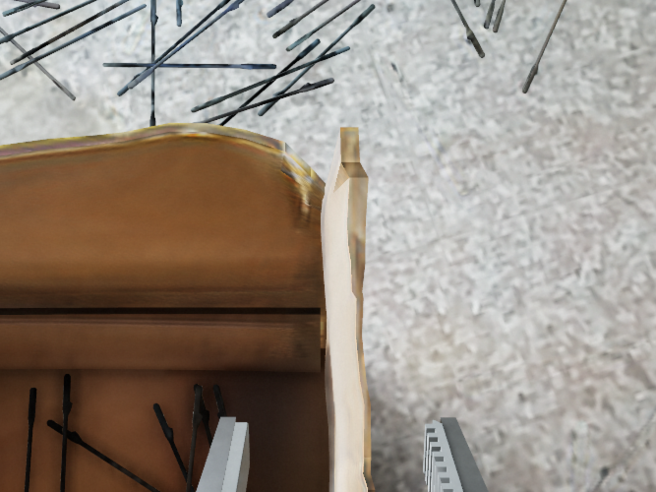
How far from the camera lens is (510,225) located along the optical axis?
0.516 meters

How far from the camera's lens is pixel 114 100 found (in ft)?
1.778

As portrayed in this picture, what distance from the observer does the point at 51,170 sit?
26.3cm

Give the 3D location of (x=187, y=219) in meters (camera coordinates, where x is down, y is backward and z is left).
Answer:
(-0.010, -0.297, 0.053)

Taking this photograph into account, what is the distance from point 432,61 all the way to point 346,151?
1.248 ft

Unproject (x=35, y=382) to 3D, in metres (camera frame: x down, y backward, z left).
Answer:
(0.082, -0.474, 0.177)

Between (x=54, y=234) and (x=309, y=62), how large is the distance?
11.11 inches

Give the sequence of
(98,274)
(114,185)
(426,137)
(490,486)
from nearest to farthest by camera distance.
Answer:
(114,185) < (98,274) < (490,486) < (426,137)

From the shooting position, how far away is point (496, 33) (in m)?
0.561

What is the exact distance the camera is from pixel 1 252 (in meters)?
0.324

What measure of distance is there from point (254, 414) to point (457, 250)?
0.166m

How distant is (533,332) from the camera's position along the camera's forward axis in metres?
0.494

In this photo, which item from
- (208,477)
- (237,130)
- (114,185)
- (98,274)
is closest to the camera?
(208,477)

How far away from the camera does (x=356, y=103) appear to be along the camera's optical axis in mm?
543

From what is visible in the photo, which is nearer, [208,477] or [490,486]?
[208,477]

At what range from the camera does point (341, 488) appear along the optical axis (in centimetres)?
22.1

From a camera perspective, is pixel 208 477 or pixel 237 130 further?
pixel 237 130

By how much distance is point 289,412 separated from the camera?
0.470m

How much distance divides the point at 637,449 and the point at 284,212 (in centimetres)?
30.4

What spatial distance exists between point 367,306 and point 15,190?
268 millimetres

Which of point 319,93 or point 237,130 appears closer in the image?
point 237,130

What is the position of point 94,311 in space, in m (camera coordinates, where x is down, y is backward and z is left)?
(0.028, -0.341, 0.101)

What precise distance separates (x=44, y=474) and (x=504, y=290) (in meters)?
0.300
